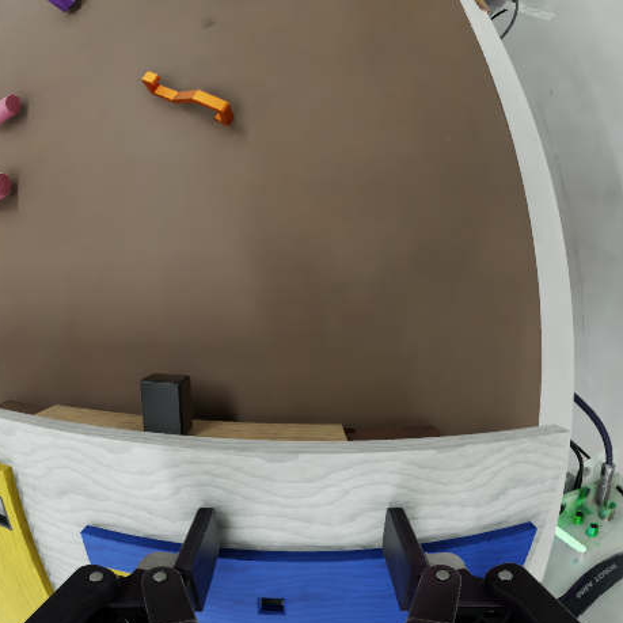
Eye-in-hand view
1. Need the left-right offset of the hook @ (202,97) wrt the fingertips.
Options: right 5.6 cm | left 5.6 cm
left 5.6 cm
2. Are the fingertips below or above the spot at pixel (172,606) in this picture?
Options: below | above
above
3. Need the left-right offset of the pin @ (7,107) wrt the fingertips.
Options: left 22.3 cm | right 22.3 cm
left 22.3 cm
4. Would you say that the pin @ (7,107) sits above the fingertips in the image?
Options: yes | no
yes
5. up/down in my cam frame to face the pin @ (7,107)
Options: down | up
up
